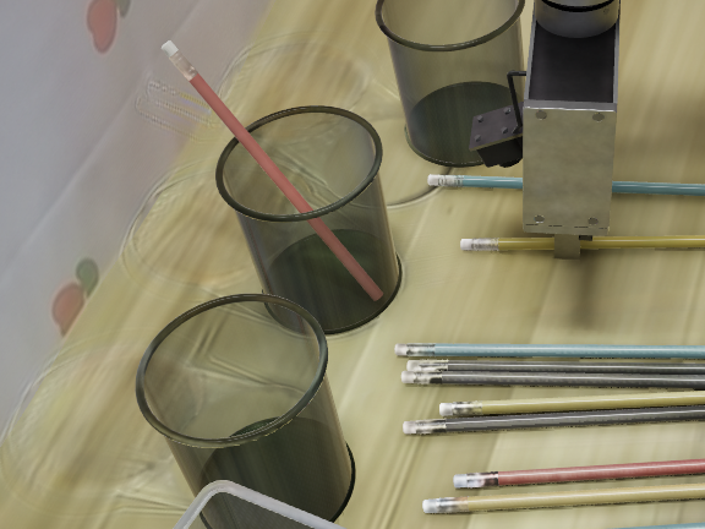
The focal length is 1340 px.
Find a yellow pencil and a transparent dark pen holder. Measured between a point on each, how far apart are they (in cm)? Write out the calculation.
Yellow pencil: at (597, 243), depth ≈ 78.5 cm
Transparent dark pen holder: at (223, 375), depth ≈ 69.0 cm
Offset in the image plane ≈ 21.4 cm
Depth offset = 78.5 − 69.0 = 9.5 cm
Straight-line distance = √(offset in the image plane² + depth offset²) = √(21.4² + 9.5²) = 23.4 cm
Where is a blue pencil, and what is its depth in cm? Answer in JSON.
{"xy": [562, 353], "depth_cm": 73.1}
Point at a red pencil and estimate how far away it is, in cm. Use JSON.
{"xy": [557, 473], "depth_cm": 67.5}
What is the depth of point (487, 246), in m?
0.795
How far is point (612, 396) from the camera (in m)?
0.705
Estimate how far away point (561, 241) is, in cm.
77.5
